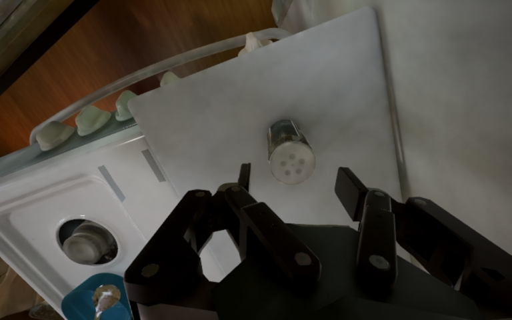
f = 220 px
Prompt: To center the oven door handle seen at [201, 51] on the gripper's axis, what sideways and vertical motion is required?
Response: Left by 12.6 cm and up by 10.3 cm.

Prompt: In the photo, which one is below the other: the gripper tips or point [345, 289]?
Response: Point [345, 289].

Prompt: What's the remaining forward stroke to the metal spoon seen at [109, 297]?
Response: 8.8 cm.

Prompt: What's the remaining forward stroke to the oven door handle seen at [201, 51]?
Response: 26.0 cm.

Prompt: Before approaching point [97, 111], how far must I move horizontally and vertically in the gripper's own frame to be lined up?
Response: Left by 28.1 cm and up by 1.5 cm.

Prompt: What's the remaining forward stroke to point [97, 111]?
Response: 18.8 cm.

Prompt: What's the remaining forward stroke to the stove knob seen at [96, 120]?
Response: 16.9 cm.

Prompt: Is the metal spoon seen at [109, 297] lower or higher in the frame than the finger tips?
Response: Lower.

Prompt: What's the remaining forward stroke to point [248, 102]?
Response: 10.5 cm.

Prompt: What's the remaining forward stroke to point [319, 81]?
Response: 10.5 cm.

